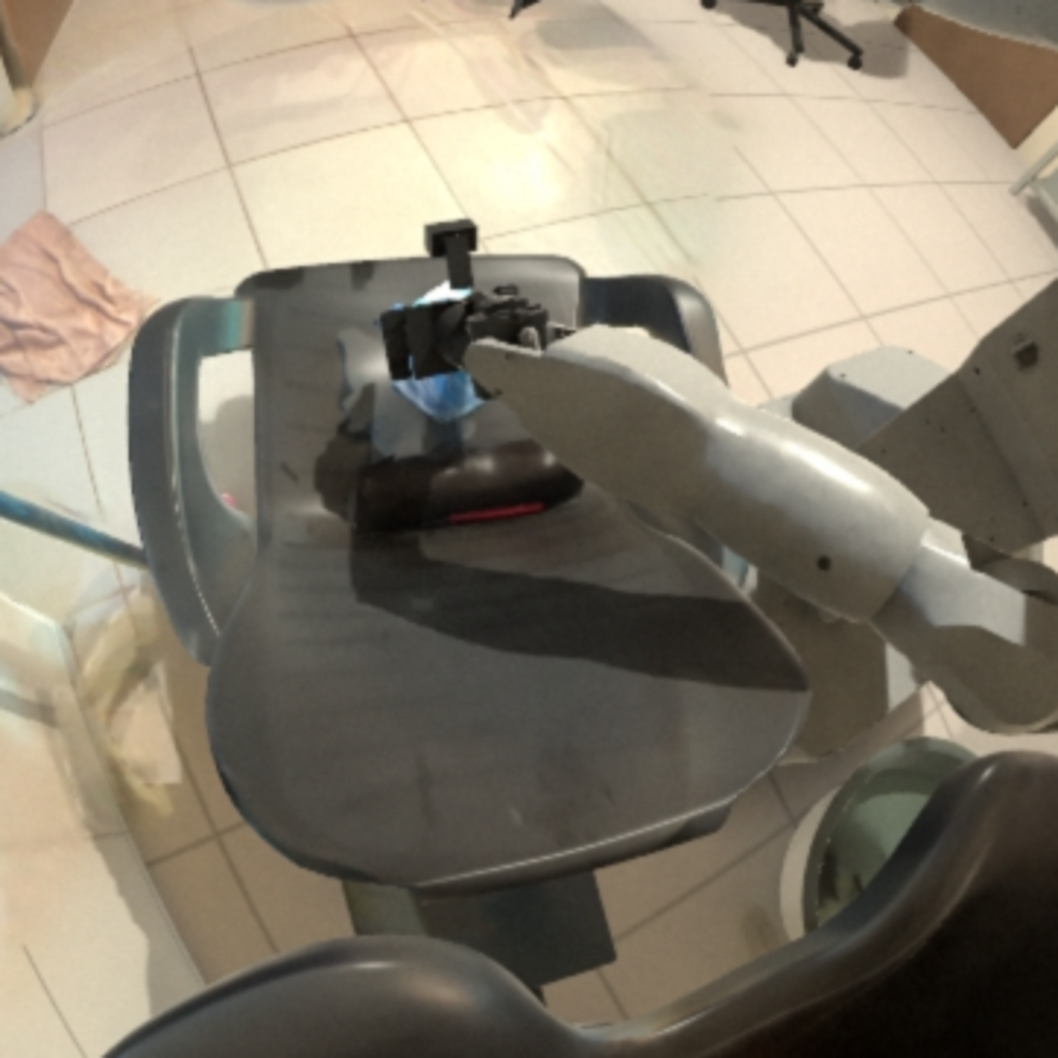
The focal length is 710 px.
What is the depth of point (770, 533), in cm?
43.5
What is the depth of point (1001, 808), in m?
0.226
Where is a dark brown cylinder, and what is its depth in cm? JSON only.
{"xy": [398, 507], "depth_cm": 68.1}
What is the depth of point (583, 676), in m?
0.501
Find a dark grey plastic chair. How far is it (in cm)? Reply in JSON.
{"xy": [489, 729], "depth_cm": 45.2}
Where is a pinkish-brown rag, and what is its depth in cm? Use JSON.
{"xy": [18, 331], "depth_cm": 98.6}
